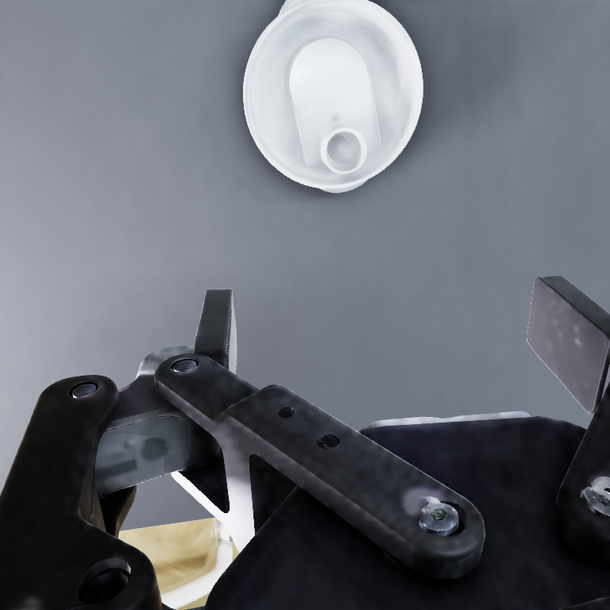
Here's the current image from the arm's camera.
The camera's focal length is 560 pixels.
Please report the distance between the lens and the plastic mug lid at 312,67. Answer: About 26.8 cm.
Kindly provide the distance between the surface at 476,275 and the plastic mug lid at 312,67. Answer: About 15.2 cm.
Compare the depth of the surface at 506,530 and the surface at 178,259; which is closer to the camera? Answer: The surface at 506,530.
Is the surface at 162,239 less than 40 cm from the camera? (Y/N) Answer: Y.
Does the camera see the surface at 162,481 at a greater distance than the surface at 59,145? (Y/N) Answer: Y.
